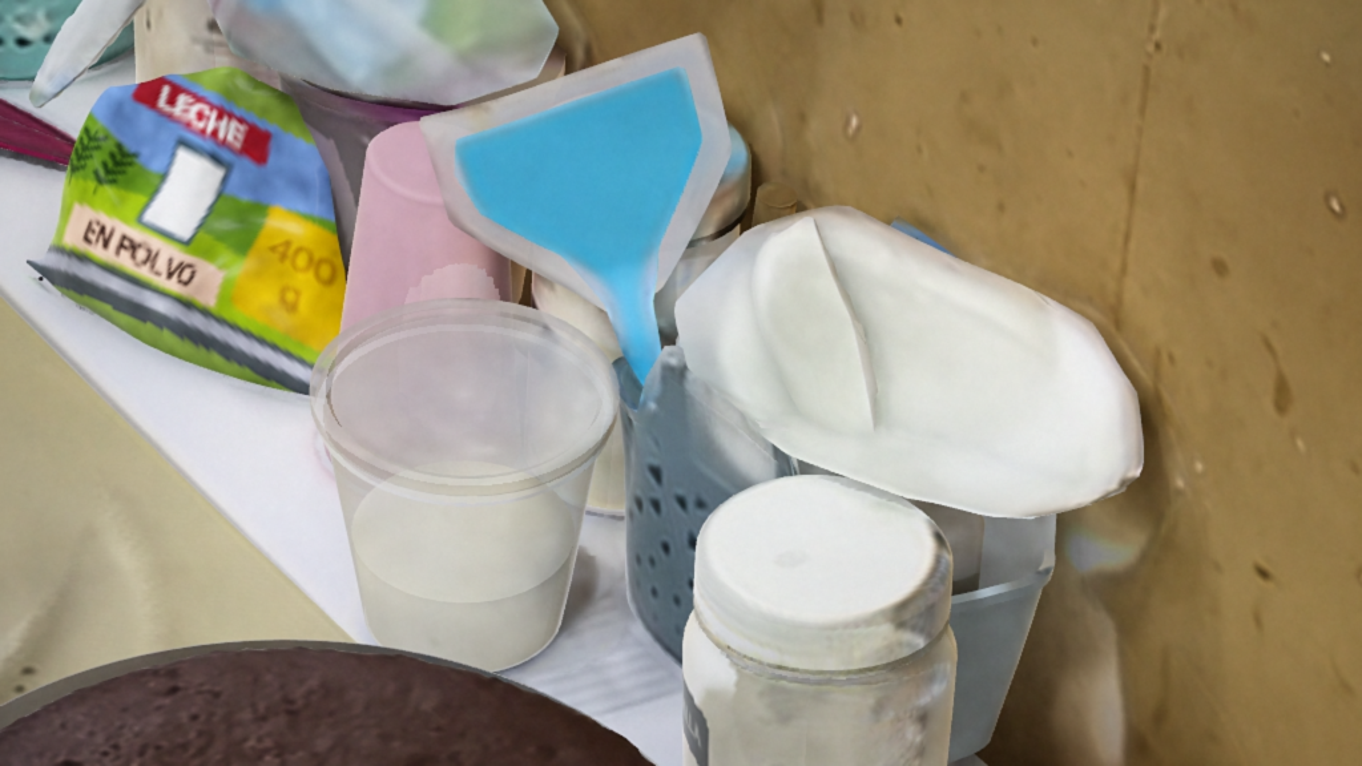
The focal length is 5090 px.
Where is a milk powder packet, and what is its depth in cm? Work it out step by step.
Location: (216, 205)
Opposite edges: (160, 351), (269, 86)
Size in the image = √((269 − 160)² + (351 − 86)²) = 287 px
Physical size ≈ 11.9 cm
Distance = focal length × physical size / size in the image = 5090 × 11.9 / 287 = 211.0 cm
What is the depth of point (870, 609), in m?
1.759
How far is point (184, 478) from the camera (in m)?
2.045
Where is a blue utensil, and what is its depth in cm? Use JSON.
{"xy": [526, 177], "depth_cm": 195.6}
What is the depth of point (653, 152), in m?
1.938
